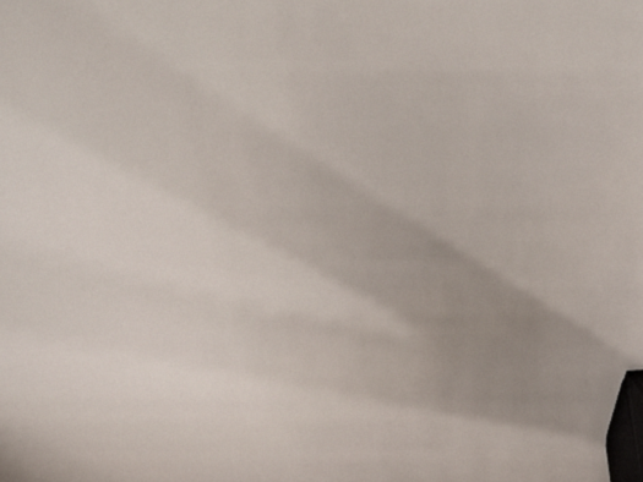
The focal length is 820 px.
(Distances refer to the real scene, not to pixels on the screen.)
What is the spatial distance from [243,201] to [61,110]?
0.062 ft

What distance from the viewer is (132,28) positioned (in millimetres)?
75

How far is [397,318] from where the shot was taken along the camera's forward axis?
9.4 centimetres

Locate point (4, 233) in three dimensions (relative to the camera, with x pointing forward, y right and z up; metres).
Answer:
(0.090, -0.033, 0.001)

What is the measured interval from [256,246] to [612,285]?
3.9 centimetres

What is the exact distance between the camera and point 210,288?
9.3 centimetres

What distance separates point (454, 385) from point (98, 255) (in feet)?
0.147

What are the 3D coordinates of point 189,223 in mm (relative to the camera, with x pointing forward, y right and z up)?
(87, -14, 2)

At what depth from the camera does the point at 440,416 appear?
4.09 inches

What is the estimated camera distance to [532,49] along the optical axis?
7.3 centimetres

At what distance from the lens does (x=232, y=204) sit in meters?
0.086

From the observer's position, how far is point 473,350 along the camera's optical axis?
0.096 m

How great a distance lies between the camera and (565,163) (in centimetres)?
8.0

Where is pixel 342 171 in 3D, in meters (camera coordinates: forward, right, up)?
(0.082, 0.002, 0.007)

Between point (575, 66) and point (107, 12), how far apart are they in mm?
41

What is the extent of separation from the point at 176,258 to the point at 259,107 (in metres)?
0.021

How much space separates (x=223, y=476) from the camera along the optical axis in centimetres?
11.4
